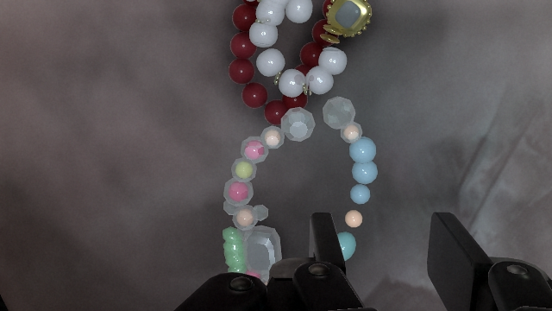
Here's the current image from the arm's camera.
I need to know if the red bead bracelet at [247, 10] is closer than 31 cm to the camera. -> Yep.
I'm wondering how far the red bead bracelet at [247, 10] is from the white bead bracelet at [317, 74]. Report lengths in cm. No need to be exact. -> Looks like 3 cm.
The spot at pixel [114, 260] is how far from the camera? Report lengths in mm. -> Roughly 231 mm from the viewpoint.
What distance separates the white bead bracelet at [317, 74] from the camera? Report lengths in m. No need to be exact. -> Looks like 0.19 m.
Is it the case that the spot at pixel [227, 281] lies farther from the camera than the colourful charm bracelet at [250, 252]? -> Nope.
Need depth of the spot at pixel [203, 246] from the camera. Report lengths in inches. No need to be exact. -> Around 9 in.
